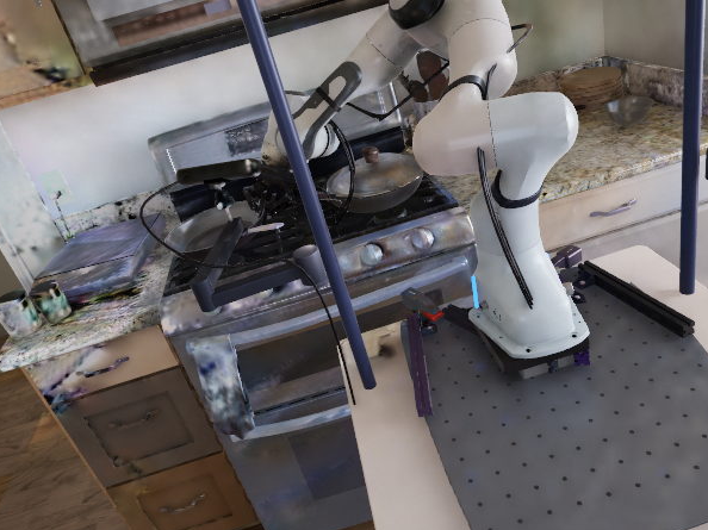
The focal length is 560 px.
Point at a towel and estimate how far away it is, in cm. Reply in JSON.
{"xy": [215, 375], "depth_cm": 129.2}
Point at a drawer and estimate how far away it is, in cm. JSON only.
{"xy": [57, 376], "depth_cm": 135.6}
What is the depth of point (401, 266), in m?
1.32
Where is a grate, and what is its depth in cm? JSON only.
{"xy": [443, 198], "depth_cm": 141.8}
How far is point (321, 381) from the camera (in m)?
1.41
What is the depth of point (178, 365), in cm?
142.0
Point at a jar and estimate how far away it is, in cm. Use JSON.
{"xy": [51, 304], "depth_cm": 137.1}
